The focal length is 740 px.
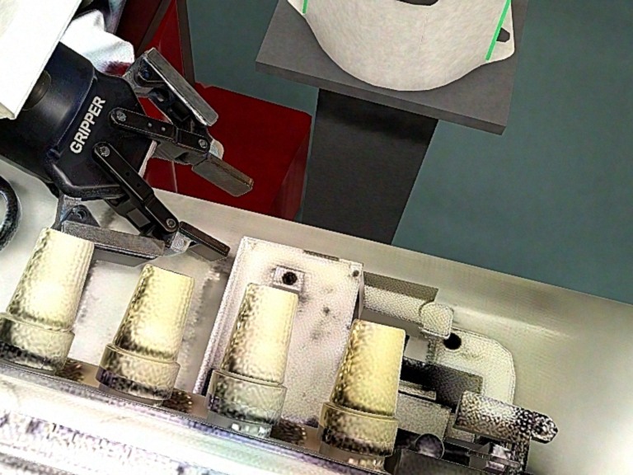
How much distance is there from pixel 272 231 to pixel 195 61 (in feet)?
3.824

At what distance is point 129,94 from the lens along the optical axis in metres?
0.449

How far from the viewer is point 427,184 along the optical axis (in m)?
1.501

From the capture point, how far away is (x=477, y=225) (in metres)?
1.468

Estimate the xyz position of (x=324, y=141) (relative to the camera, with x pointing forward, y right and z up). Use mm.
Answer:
(734, 8, 95)

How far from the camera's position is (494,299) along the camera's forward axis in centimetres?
50.0

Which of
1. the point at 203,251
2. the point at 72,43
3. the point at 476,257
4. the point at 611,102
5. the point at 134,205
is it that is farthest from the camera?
the point at 611,102

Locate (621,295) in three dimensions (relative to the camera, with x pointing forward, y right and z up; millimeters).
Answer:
(1423, 586, -111)

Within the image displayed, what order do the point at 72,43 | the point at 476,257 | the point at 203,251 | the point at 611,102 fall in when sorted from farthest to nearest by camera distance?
the point at 611,102 > the point at 476,257 > the point at 72,43 > the point at 203,251

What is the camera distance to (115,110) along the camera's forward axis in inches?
17.08

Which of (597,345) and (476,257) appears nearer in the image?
(597,345)

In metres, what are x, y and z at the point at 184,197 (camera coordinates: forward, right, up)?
(0.530, -0.095, 0.029)

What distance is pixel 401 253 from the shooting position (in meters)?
0.520

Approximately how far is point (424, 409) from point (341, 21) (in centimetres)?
28.1

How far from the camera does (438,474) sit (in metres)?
0.232

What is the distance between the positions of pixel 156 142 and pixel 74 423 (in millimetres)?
267

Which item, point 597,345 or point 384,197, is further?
point 384,197

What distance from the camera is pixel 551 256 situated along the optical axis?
1449 mm

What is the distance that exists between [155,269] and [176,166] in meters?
0.905

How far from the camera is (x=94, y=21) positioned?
79.2cm

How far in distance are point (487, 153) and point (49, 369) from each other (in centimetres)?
139.4

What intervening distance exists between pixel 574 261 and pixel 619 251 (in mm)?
99

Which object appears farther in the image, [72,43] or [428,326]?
[72,43]
